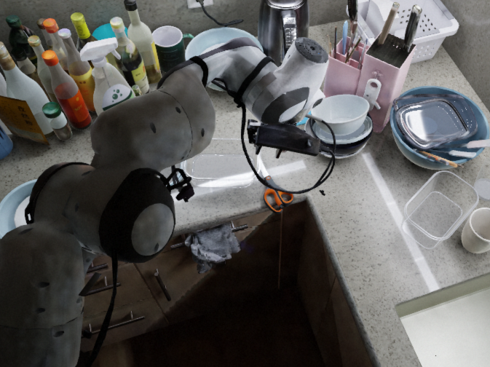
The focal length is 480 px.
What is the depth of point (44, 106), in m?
1.208
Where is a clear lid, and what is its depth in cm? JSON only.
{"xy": [436, 129], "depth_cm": 125.2}
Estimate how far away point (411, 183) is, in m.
1.290
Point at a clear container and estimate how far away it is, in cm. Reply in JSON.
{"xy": [446, 201], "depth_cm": 126.5}
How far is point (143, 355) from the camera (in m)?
1.846
